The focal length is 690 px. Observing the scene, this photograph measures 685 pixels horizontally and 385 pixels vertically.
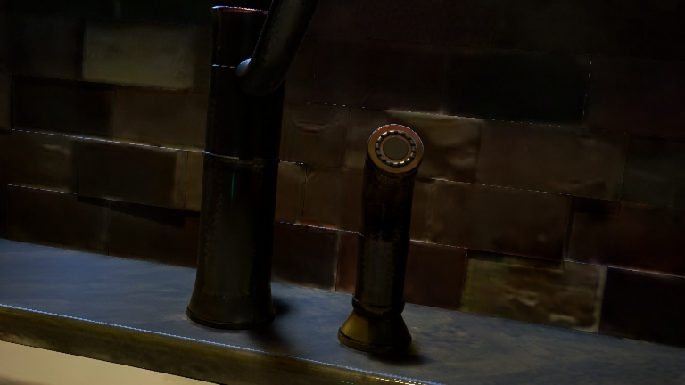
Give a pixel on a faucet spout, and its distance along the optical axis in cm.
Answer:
(251, 76), 38.9 cm

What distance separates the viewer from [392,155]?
0.387 m

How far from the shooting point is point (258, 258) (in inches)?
17.49

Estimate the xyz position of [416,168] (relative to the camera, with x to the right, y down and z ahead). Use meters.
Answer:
(0.041, -0.013, 0.387)

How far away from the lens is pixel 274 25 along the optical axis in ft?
1.141

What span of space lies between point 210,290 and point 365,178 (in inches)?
4.90

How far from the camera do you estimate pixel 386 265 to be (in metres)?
0.423

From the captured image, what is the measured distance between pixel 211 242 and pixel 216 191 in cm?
3.3

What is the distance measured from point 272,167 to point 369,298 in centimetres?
10.3

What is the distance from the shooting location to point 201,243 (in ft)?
1.467

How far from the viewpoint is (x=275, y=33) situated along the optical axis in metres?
0.351

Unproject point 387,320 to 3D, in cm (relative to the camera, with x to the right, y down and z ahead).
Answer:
(2.8, 7.9, 42.9)

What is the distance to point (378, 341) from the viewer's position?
1.389 feet

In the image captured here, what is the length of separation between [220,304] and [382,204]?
122mm

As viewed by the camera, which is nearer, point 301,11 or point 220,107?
point 301,11

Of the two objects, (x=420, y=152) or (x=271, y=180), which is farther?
(x=271, y=180)

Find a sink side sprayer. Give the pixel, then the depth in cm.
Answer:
[385, 284], 42.5 cm

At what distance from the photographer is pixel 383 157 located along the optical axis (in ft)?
1.268

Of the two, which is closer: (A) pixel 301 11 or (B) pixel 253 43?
(A) pixel 301 11
